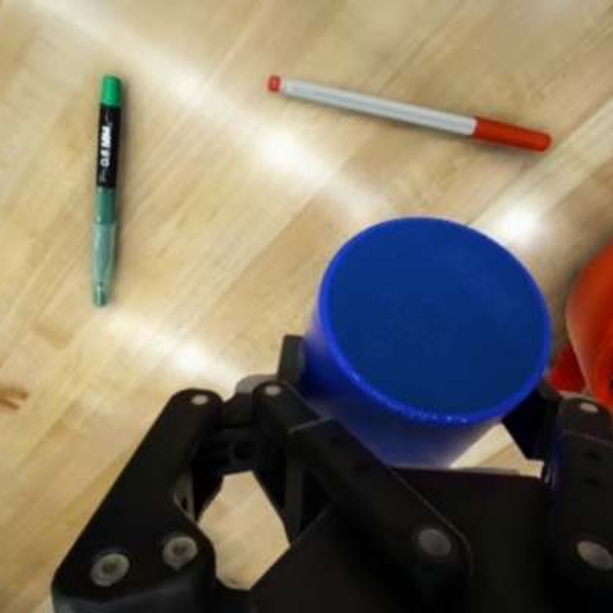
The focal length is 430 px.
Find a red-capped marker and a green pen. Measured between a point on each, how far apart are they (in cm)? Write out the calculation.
Red-capped marker: pixel (457, 124), depth ≈ 22.1 cm
Green pen: pixel (112, 106), depth ≈ 22.1 cm
Offset across the image ≈ 17.8 cm
Depth offset = 22.1 − 22.1 = 0.0 cm
Distance = √(offset across the image² + depth offset²) = √(17.8² + 0.0²) = 17.8 cm
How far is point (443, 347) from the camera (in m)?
0.11
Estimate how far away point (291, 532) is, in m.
0.10
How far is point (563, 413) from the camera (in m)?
0.11
